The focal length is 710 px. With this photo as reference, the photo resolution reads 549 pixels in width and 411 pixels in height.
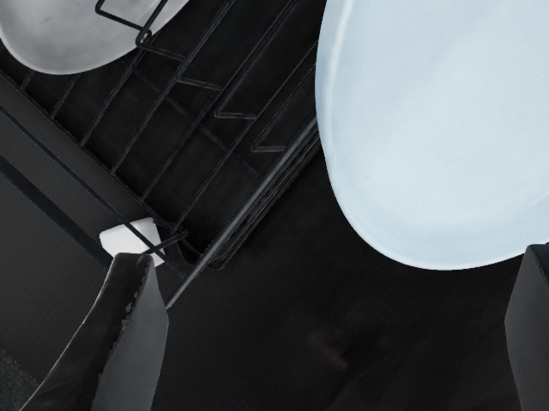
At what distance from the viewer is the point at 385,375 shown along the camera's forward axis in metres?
0.48

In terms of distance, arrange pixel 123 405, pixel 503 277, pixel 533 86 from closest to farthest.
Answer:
pixel 123 405
pixel 533 86
pixel 503 277

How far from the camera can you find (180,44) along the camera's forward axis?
18.49 inches

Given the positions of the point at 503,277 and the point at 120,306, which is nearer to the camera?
the point at 120,306

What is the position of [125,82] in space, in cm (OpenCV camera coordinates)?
(-10.1, -8.4, 48.5)

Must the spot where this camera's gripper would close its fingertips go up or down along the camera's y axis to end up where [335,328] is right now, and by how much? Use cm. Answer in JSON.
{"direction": "down", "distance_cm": 6.8}

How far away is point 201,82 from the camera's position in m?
0.40

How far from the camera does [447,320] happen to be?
1.513 feet

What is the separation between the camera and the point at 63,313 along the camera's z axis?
0.54 m

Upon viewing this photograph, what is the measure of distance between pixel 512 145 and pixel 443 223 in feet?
0.12

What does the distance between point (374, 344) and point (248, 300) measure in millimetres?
92

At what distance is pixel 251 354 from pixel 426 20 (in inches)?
13.59

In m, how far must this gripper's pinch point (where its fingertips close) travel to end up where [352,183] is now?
0.10

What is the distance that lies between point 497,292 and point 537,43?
250mm

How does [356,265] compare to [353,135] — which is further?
[356,265]

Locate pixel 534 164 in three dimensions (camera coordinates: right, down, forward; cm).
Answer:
(9.9, -1.5, 27.1)

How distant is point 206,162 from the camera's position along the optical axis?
1.567 ft

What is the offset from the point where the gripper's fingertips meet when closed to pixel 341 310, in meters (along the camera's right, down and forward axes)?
(0.034, 0.055, 0.346)

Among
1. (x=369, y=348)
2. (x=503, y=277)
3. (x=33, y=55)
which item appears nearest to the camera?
(x=33, y=55)

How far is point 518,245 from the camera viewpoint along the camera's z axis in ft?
0.88

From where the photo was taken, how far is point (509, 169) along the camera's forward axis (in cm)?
26.5

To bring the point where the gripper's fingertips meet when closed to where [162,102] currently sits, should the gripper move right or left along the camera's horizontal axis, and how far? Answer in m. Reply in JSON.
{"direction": "left", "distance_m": 0.087}

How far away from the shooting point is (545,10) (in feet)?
0.73

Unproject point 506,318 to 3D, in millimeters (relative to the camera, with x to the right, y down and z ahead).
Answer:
(45, 22, 139)

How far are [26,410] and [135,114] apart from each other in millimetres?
406

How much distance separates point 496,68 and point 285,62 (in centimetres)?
23.7

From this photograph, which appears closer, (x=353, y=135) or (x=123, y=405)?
(x=123, y=405)
